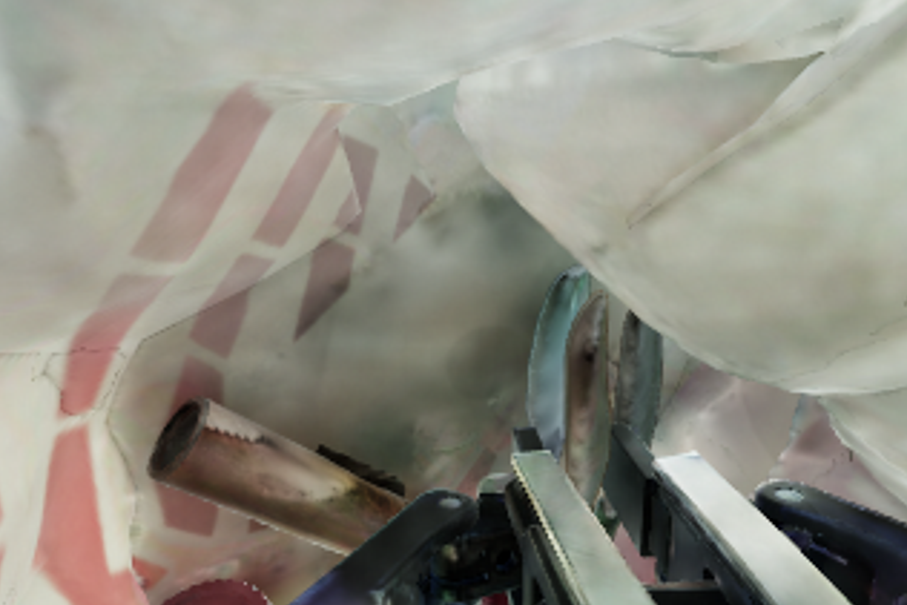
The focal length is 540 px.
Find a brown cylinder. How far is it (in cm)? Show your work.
Pixel: (268, 474)
Edges: (261, 524), (295, 441)
Span in pixels = √((295 − 261)² + (524 − 441)²) = 90 px
Physical span ≈ 2.5 cm
Distance = focal length × physical span ÷ span in pixels = 540 × 2.5 ÷ 90 = 15.0 cm
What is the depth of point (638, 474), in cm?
13.5
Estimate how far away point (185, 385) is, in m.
0.154
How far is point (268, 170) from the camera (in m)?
0.094
